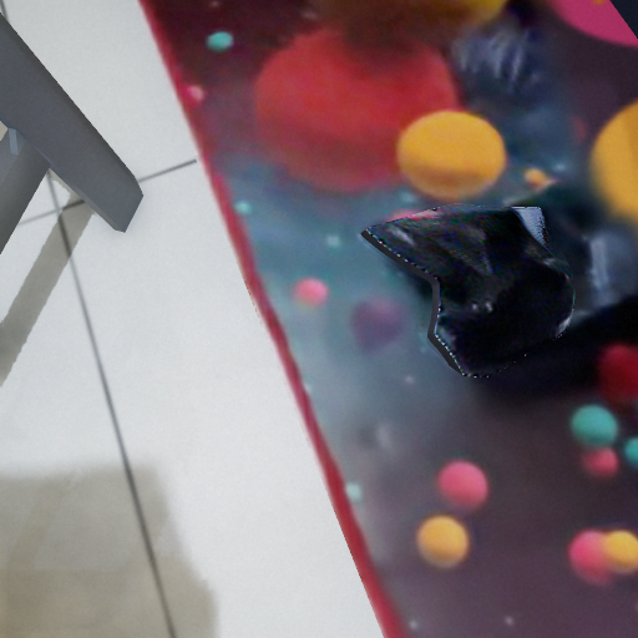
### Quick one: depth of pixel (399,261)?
around 23.9 inches

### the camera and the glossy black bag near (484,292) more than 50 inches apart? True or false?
false

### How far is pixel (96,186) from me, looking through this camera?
around 24.5 inches

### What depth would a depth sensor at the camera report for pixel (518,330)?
around 22.0 inches

